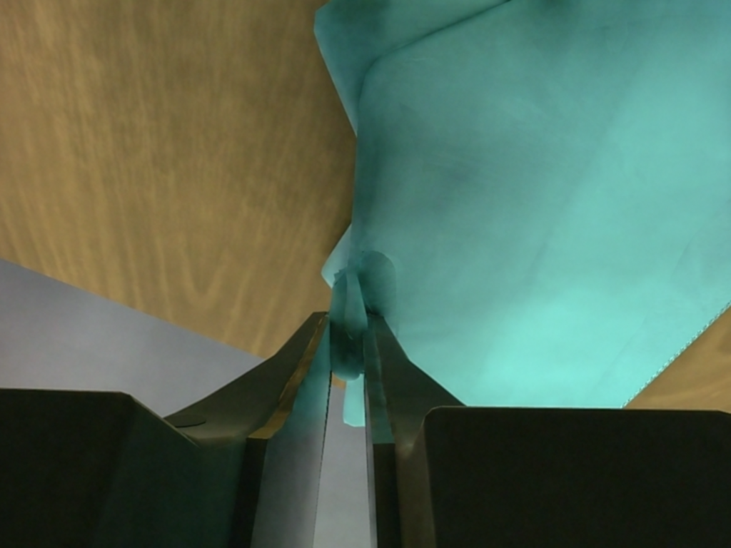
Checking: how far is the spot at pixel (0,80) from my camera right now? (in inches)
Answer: Roughly 6.3 inches.
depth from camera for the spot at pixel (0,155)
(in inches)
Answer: Roughly 7.3 inches.
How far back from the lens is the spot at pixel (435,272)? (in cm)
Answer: Roughly 13.9 centimetres.
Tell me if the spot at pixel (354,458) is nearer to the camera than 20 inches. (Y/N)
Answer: Y.
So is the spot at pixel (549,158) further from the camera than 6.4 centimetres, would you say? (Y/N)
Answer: Y.
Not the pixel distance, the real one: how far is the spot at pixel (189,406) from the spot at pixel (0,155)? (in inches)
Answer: Roughly 5.9 inches.
